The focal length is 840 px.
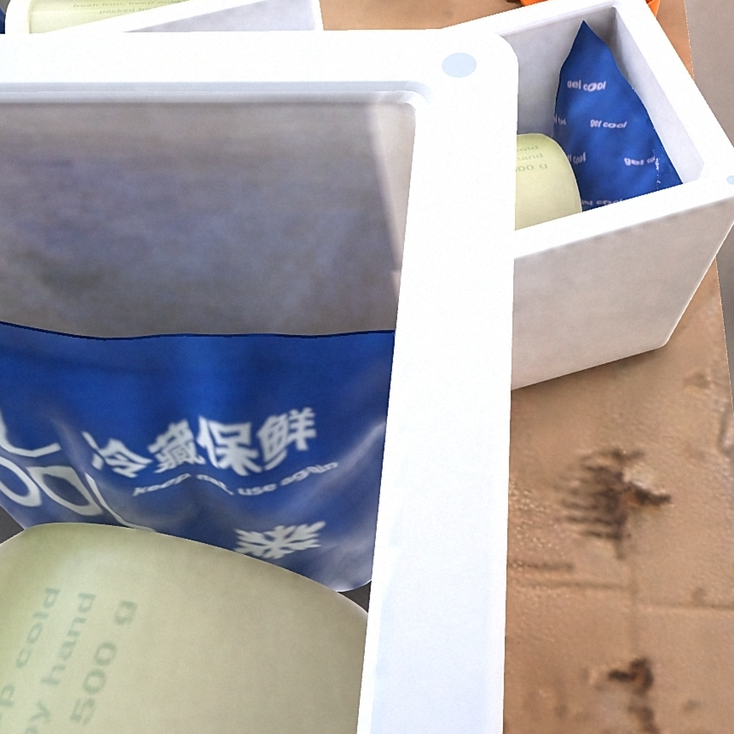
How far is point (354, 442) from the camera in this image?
0.146 meters

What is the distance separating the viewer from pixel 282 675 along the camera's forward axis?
14.3 cm

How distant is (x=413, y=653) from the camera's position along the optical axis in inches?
3.48

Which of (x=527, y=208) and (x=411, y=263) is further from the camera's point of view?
(x=527, y=208)

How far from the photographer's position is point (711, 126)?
38.3 centimetres

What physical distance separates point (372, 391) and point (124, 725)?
0.065 metres

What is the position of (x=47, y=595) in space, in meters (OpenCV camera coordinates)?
(-0.054, 0.039, 0.144)

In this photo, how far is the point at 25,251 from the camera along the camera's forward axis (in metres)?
0.175

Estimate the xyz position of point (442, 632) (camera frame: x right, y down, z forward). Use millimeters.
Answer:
(8, 28, 89)

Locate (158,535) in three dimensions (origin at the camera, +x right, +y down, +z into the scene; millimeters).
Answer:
(-37, 30, 150)

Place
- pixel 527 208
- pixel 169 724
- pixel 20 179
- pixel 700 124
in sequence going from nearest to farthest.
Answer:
1. pixel 169 724
2. pixel 20 179
3. pixel 700 124
4. pixel 527 208

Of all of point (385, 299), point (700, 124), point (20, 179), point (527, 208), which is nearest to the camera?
point (20, 179)

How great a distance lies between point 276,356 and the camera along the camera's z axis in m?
0.131

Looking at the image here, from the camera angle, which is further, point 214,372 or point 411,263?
point 214,372

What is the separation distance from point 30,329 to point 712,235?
339 mm

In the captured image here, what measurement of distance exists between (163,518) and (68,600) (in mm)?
27

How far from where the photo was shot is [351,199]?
149 mm

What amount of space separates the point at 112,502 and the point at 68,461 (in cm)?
1.1

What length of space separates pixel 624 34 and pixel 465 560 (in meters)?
0.400

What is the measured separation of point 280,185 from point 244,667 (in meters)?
0.083

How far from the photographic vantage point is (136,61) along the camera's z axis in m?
0.137

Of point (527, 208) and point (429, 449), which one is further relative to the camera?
point (527, 208)

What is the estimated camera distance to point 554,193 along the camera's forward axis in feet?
1.394
